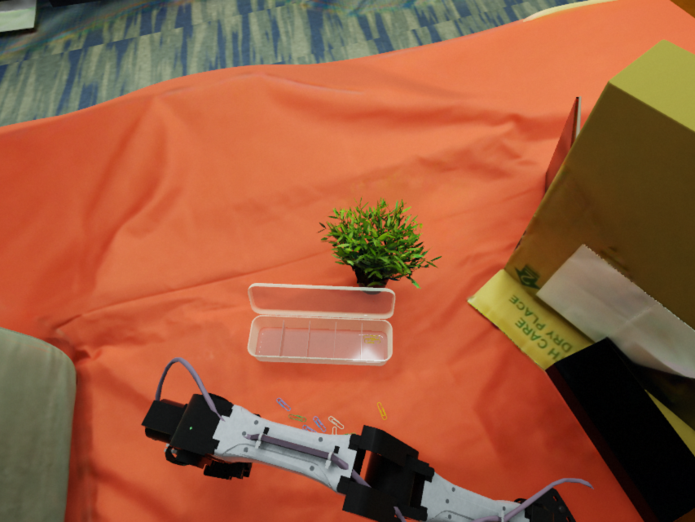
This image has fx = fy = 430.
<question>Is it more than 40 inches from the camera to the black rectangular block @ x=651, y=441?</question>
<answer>no</answer>
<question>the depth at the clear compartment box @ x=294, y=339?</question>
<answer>36.1 inches</answer>
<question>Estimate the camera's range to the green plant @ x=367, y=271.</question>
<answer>32.5 inches</answer>
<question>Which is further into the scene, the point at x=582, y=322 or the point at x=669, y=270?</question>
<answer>the point at x=582, y=322</answer>
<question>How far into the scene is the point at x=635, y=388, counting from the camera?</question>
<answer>31.6 inches</answer>
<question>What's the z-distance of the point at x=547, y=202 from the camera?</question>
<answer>30.0 inches</answer>
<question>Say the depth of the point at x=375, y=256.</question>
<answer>32.0 inches</answer>
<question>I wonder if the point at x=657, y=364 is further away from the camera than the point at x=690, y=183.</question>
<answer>yes</answer>
